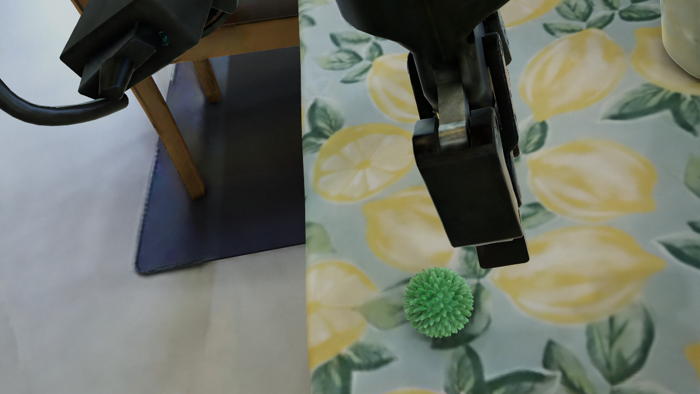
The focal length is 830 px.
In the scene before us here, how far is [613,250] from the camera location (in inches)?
18.41

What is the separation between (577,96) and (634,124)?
0.05 m

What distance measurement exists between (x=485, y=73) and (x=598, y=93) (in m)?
0.28

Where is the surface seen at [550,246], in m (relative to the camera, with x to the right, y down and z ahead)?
(0.117, 0.029, 0.482)

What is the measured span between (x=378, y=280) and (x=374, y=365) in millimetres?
58

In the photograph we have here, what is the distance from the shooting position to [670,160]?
1.634ft

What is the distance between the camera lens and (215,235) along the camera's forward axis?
161.7 centimetres

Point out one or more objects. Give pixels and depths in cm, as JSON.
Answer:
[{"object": "green spiky ball", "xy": [430, 298], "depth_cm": 44.3}]

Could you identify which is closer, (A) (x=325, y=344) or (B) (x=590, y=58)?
(A) (x=325, y=344)

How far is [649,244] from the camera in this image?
0.46 m

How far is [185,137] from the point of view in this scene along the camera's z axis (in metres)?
1.84

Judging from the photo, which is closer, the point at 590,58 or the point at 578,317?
the point at 578,317

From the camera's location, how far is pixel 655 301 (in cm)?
44.0

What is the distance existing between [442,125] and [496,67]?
42 mm

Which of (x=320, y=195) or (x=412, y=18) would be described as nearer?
(x=412, y=18)

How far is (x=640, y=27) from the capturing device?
22.90 inches

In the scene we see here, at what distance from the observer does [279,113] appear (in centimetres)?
180.8

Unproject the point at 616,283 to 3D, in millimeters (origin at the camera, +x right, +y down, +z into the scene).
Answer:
(147, 47, 454)
